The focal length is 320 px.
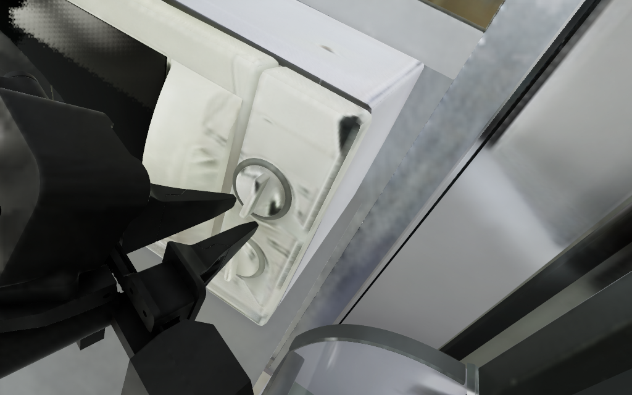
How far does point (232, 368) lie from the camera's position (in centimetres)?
11.8

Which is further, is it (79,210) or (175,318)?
(175,318)

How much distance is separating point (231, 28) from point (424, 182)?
0.41 metres

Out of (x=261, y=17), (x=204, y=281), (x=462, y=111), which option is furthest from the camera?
(x=462, y=111)

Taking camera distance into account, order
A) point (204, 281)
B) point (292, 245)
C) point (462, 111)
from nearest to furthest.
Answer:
point (204, 281)
point (292, 245)
point (462, 111)

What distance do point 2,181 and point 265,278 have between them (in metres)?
0.21

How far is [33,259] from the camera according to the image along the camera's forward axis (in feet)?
0.30

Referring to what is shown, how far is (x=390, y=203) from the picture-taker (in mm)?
582

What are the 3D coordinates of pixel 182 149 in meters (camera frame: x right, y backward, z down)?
(-0.096, -0.227, -0.035)

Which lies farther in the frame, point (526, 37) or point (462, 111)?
point (462, 111)

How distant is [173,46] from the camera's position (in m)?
0.21

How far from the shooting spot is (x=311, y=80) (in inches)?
8.43

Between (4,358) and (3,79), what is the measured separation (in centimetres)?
9.4

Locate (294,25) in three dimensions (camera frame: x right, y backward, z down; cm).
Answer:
(-2.2, -31.3, -17.0)

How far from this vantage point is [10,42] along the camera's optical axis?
275 millimetres

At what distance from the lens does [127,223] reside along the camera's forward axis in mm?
108

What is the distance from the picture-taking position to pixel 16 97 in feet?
0.30

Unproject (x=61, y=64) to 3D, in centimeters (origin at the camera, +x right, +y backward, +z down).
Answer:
(-21.1, -26.2, -11.0)

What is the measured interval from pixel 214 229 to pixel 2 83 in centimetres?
19.4

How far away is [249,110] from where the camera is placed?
0.21m

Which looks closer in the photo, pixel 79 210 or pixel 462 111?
pixel 79 210

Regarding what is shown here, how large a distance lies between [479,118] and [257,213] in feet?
1.25
